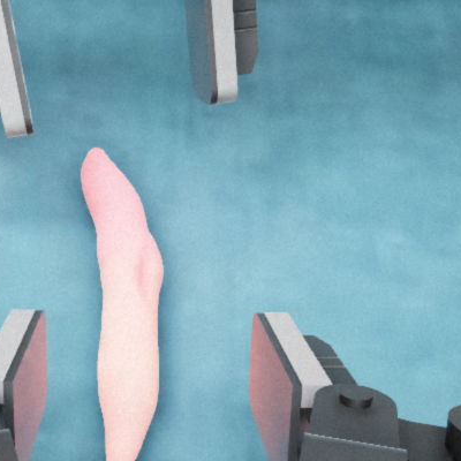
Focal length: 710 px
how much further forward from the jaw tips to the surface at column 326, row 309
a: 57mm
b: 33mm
a: 57mm
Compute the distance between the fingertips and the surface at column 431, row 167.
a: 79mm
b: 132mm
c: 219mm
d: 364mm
b: 132mm
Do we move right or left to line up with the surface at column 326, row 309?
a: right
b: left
a: right
